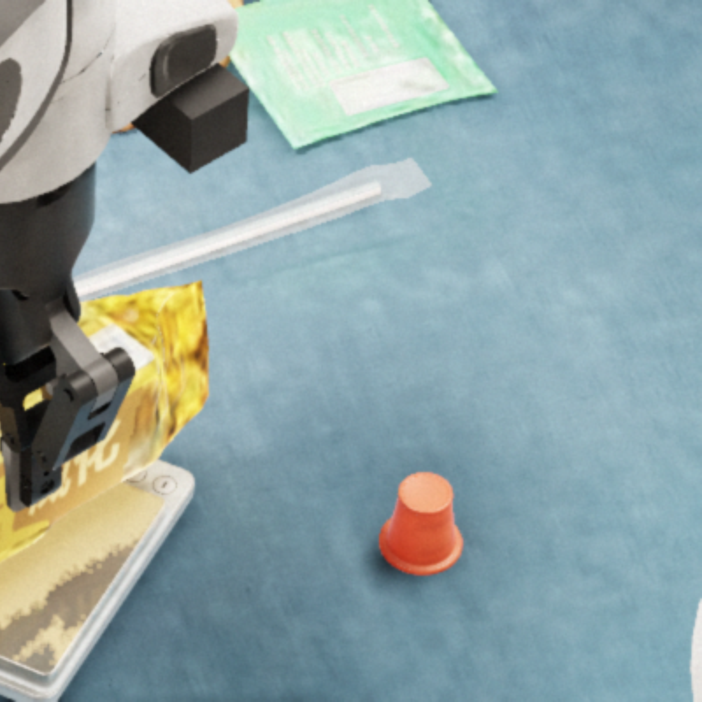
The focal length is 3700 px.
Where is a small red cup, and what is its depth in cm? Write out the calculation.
Position in the image: (432, 536)
Opposite edges: (407, 477), (427, 575)
Span in the image = √((427 − 407)² + (575 − 477)²) = 100 px
Real span ≈ 3.8 cm
Depth = focal length × real span / span in the image = 3700 × 3.8 / 100 = 140.6 cm
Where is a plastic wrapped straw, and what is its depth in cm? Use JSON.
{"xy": [365, 193], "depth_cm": 153.4}
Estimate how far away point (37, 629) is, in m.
1.36
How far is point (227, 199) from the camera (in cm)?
153.8
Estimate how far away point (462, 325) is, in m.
1.49
